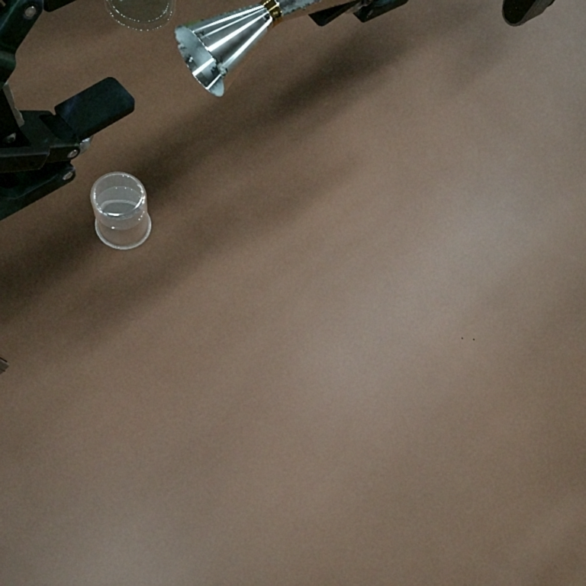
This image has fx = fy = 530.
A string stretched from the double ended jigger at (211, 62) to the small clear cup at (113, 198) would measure 15.7 centimeters.
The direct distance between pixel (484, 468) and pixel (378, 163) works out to 32.5 centimeters.
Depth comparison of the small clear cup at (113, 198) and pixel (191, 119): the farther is pixel (191, 119).
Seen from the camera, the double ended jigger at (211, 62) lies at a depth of 32.3 centimeters.
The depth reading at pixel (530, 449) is 51.1 centimeters.
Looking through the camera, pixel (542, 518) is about 49.1 centimeters away.
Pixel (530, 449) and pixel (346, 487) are 19.0 centimeters apart.
